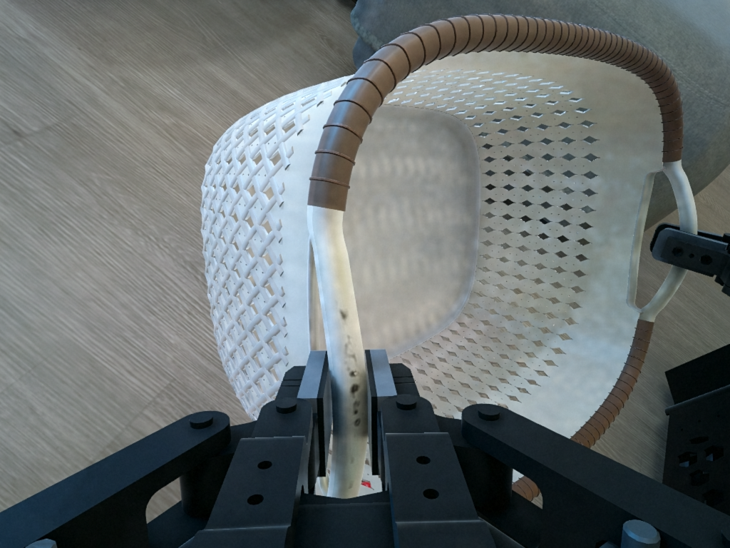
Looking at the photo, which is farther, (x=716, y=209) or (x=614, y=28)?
(x=716, y=209)

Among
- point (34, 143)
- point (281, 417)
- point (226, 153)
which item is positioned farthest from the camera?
point (34, 143)

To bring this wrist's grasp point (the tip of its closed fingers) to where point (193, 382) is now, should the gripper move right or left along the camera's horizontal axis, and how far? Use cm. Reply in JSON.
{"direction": "left", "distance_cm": 16.1}

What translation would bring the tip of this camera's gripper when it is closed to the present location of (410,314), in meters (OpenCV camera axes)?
(0.043, -0.002, 0.247)

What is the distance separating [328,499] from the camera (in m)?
0.084

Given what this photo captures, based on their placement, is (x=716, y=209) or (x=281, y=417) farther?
(x=716, y=209)

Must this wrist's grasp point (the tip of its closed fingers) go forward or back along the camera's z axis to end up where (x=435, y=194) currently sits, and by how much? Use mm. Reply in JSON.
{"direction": "forward", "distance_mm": 235}

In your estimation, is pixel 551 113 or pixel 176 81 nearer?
pixel 551 113

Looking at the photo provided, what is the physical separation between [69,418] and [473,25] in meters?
0.432

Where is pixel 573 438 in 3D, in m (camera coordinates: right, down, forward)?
(0.131, 0.103, 0.302)

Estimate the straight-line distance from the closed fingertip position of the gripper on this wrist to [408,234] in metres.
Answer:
0.235

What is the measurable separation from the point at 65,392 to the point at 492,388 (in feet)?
1.549

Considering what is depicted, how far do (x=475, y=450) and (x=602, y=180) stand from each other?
300 millimetres

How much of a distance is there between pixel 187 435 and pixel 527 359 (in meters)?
0.320

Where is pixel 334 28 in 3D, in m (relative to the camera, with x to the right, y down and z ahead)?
(-0.059, -0.479, 0.943)

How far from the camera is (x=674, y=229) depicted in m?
0.320

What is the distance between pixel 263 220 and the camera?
0.613 ft

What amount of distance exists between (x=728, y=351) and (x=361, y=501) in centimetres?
78.2

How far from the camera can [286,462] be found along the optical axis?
0.083 m

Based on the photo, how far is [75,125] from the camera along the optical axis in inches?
22.43

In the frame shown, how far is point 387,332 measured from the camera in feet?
1.261

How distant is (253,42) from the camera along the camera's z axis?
807 millimetres

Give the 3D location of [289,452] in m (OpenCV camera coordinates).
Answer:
(-0.013, 0.032, 0.086)

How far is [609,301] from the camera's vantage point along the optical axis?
35.8cm

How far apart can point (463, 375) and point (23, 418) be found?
359 mm

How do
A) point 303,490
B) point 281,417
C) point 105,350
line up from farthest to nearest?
point 105,350 > point 281,417 > point 303,490

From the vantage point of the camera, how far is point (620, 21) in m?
0.607
